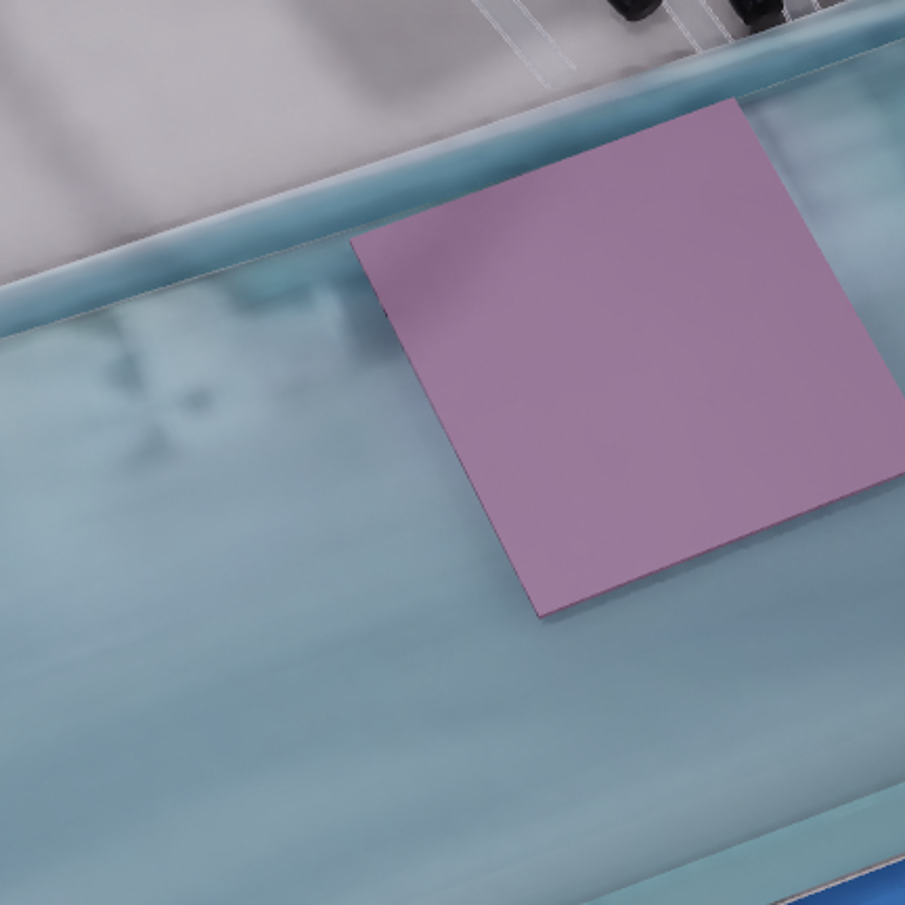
Edge to edge, the pink paper seen at (575,365) spans 6.0 centimetres.
